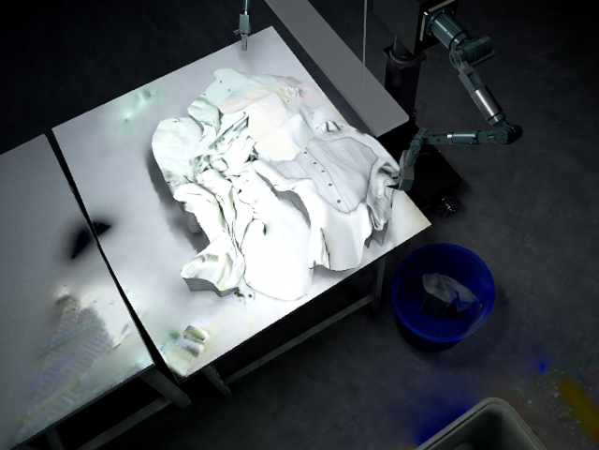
I want to know how far the crumpled white garment near [227, 188] is from the white cloth near [275, 97].
(a) 55 cm (b) 115 cm
a
I want to know how far the surface at [210, 143] is from the surface at [412, 45].
(a) 177 cm (b) 101 cm
b
I want to know how far the surface at [287, 246] is from the surface at [253, 142].
(a) 87 cm (b) 56 cm (c) 36 cm (d) 23 cm
b
I want to know how far the surface at [448, 449] is from the surface at [424, 349].
(a) 54 cm (b) 26 cm (c) 111 cm
a
Estimate depth: the crumpled white garment near [227, 188].
(a) 361 cm (b) 253 cm
b
Camera distance of the white cloth near [275, 97]?
(a) 277 cm (b) 127 cm
a
From the viewpoint of this shot, is the surface at [253, 142] under 500 cm away?
(a) No (b) Yes
b
Determine whether the surface at [210, 143] is located at a distance greater than 200 cm from the camera.
(a) No (b) Yes
b
